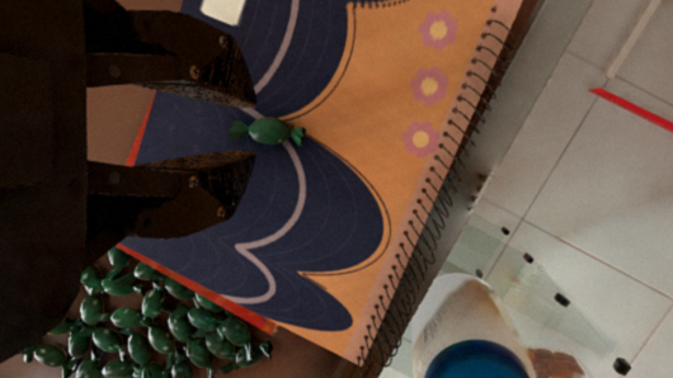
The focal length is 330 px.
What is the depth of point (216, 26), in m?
0.213
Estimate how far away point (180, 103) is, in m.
0.221
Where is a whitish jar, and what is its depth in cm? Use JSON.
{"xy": [445, 303], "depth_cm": 43.0}
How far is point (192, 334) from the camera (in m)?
0.282
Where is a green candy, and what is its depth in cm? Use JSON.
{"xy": [164, 335], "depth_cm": 28.1}
